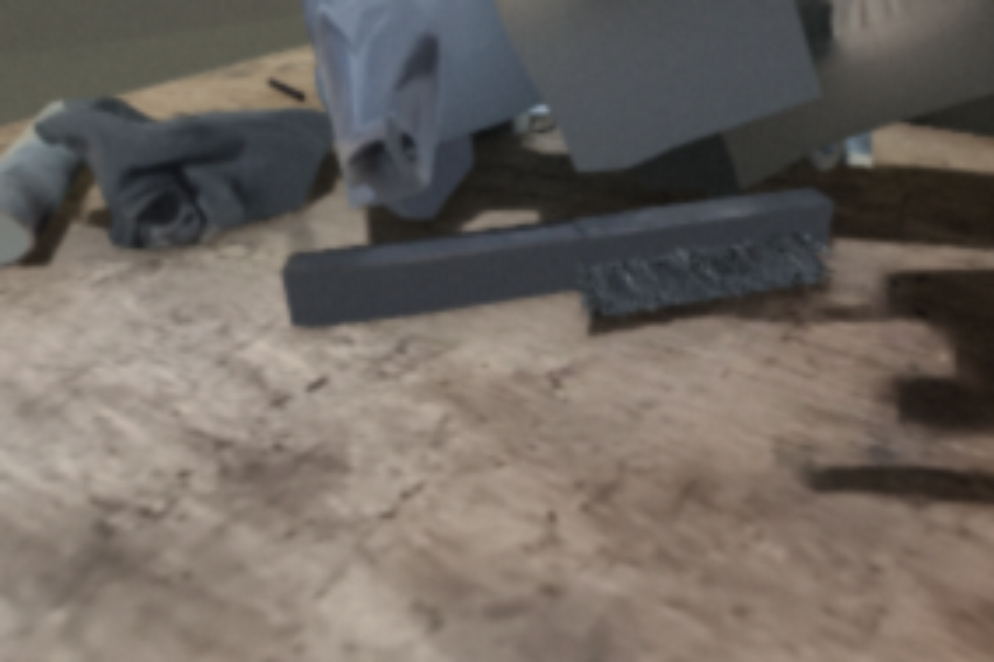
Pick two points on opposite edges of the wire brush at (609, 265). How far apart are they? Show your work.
Physical span: about 21.9 cm
Edges: (287, 306), (825, 239)
Span in the image = sqrt((825 - 287)^2 + (306 - 239)^2) = 542 px
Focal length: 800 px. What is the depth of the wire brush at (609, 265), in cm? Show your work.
Distance = focal length * physical span / span in the image = 800 * 21.9 / 542 = 32.3 cm
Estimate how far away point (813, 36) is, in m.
0.314
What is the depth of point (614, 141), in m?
0.338
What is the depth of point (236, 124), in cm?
38.3
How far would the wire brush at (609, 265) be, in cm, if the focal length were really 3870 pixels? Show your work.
Distance = focal length * physical span / span in the image = 3870 * 21.9 / 542 = 156.4 cm
